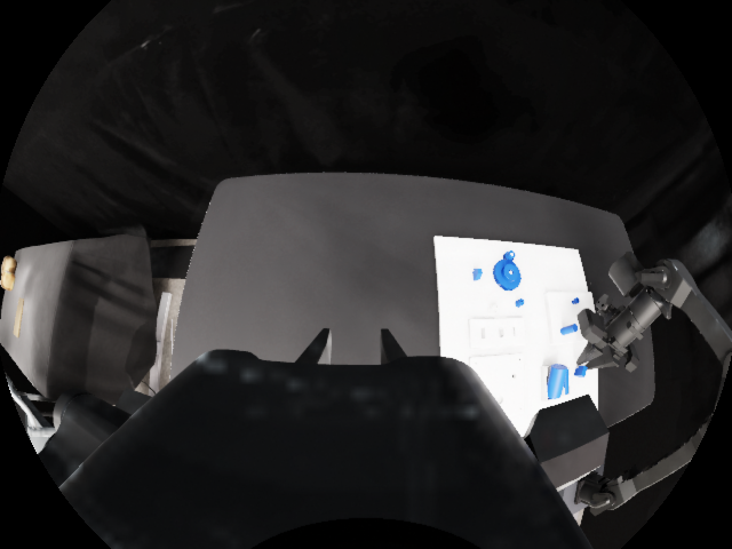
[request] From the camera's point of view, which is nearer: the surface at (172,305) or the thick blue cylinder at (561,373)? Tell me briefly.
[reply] The thick blue cylinder at (561,373) is closest.
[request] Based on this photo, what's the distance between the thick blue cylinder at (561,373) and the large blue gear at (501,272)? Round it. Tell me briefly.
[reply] That's roughly 22 cm.
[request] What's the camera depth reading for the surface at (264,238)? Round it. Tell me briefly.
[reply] Depth: 48 cm.
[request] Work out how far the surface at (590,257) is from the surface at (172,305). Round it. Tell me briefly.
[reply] approx 190 cm
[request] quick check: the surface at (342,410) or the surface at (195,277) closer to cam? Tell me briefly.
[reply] Pretty sure it's the surface at (342,410).
